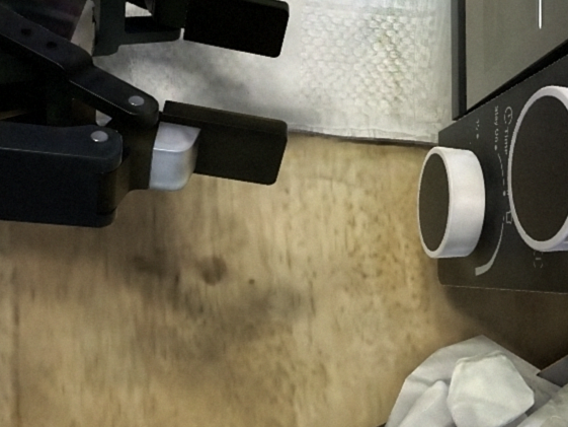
the surface at [257, 59] observed depth: 33.5 cm
the surface at [162, 259] z distance from camera: 33.6 cm
3D dist the surface at [162, 259] to the surface at [397, 408]: 12.8 cm
